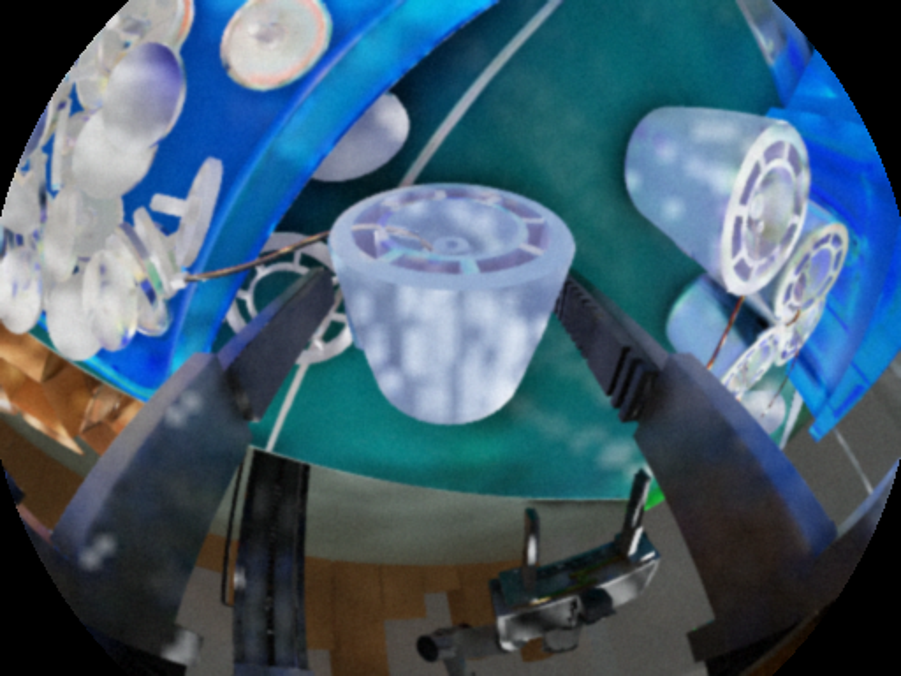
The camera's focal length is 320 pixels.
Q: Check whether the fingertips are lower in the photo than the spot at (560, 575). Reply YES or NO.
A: NO
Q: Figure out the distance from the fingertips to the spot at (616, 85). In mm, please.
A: 95 mm
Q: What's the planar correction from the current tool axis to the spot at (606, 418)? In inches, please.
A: 4.6 in to the right / 4.8 in down
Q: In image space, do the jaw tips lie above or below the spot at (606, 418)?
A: above
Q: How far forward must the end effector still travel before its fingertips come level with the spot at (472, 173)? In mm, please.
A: 17 mm
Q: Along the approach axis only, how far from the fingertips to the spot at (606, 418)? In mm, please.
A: 58 mm
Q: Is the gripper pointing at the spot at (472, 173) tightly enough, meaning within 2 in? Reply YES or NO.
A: YES
